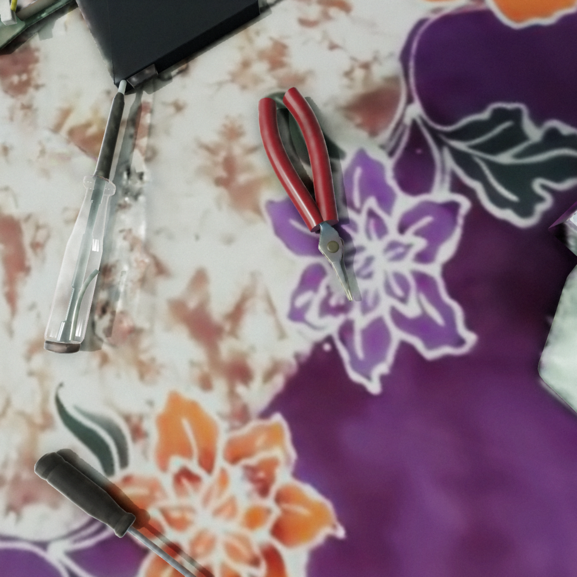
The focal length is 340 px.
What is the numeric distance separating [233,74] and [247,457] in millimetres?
191

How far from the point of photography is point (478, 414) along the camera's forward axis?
0.151 m

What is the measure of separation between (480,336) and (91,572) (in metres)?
0.207

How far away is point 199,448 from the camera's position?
0.515 feet

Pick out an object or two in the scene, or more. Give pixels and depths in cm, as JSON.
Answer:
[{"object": "clear screwdriver", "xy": [71, 286], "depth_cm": 15.3}, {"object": "small black screwdriver", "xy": [95, 501], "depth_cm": 14.9}, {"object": "red pliers", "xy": [272, 144], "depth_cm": 15.9}]

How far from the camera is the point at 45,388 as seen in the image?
0.540 ft

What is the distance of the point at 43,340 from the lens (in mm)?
167

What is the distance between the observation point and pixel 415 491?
14.9cm

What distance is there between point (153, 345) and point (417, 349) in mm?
124

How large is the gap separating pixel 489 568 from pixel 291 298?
0.143 meters

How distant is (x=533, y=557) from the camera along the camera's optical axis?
0.144 m

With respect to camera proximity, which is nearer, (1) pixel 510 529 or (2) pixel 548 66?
(1) pixel 510 529

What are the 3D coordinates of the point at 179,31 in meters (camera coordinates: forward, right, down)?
(0.171, -0.055, -0.130)

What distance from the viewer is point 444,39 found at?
17.1 centimetres

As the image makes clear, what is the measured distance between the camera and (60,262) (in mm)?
171

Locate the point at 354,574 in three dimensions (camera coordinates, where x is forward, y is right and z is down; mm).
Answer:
(147, 29, 125)
